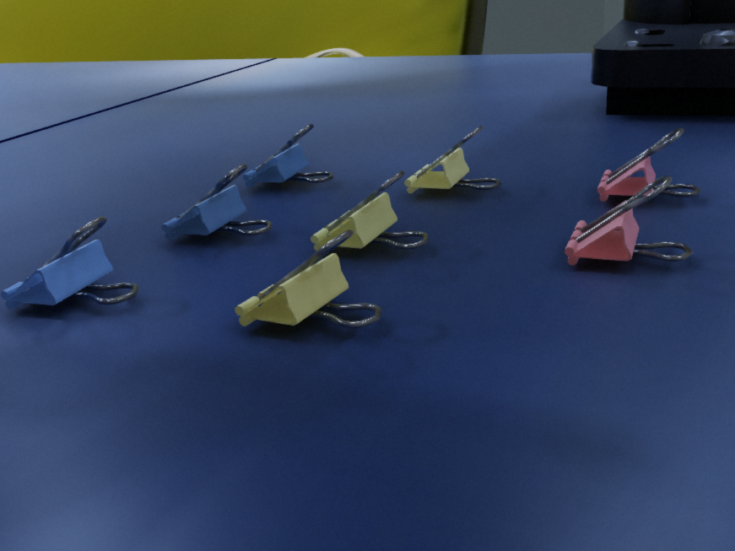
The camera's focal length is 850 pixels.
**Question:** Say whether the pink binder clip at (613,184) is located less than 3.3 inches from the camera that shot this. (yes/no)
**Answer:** no

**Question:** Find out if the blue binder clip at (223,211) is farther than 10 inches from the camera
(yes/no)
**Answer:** no

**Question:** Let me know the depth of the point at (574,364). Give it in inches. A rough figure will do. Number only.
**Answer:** 4

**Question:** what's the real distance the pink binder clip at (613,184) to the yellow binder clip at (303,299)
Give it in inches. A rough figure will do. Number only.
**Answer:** 3

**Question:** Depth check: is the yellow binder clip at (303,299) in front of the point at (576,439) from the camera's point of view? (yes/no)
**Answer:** no

